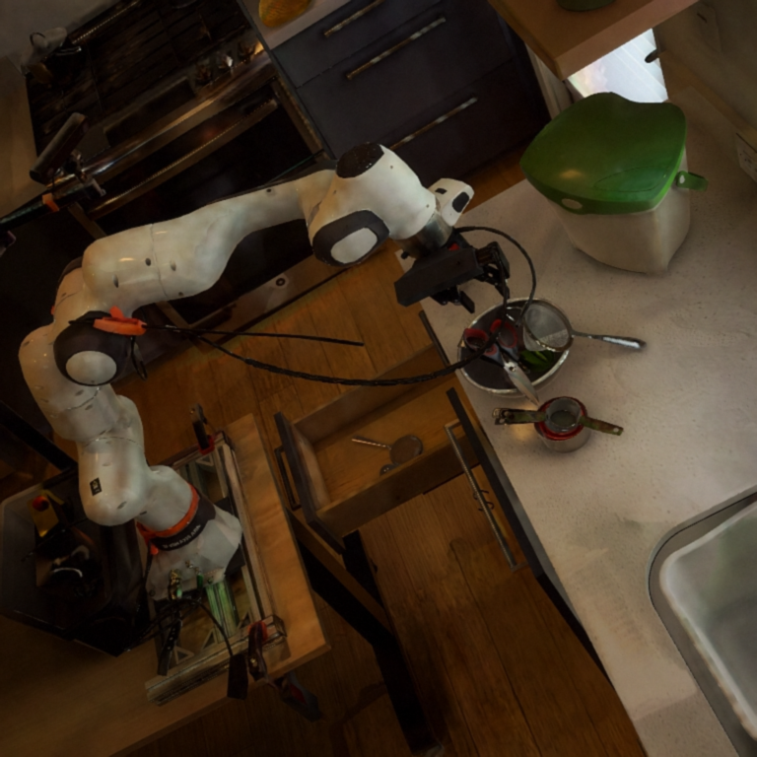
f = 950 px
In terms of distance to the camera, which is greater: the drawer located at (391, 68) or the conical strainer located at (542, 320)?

The drawer sits farther back.

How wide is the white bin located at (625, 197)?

Roughly 0.29 meters.

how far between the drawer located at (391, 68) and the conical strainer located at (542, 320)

Approximately 1.60 meters.

